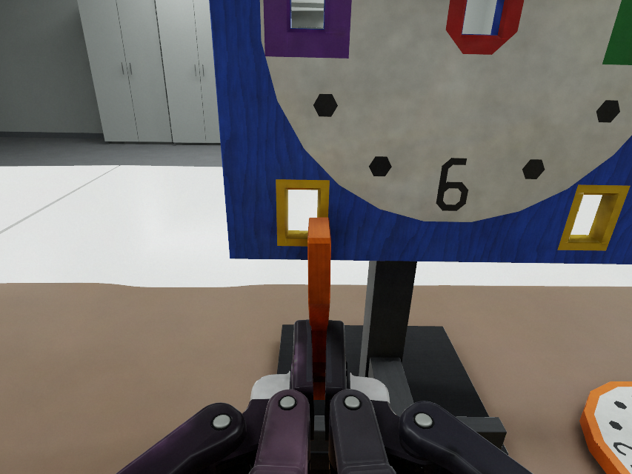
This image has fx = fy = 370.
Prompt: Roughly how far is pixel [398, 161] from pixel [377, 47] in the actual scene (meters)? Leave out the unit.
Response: 0.037

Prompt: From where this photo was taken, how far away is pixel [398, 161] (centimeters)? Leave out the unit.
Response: 13.0

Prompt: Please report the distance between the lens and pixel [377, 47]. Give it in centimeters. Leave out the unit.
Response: 11.5

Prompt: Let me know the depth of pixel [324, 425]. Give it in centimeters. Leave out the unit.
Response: 20.0

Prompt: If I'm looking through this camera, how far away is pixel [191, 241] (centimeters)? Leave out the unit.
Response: 55.2

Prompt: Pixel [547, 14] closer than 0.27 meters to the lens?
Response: Yes

